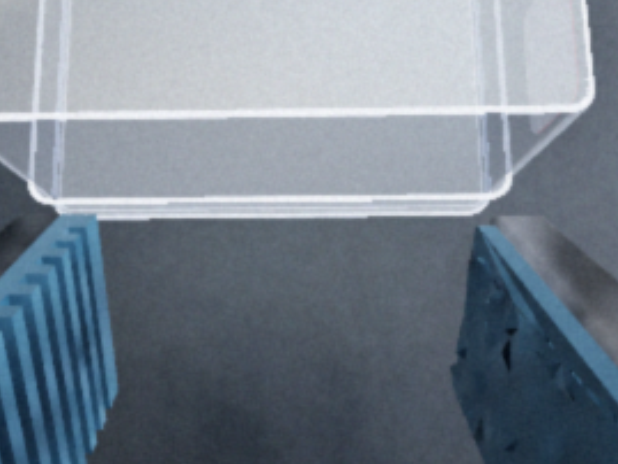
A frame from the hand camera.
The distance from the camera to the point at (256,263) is 14 cm.
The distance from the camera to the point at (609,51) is 15 cm.
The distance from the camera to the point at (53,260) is 6 cm.
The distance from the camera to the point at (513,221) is 7 cm.
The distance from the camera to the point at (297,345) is 14 cm.
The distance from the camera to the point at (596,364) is 5 cm.
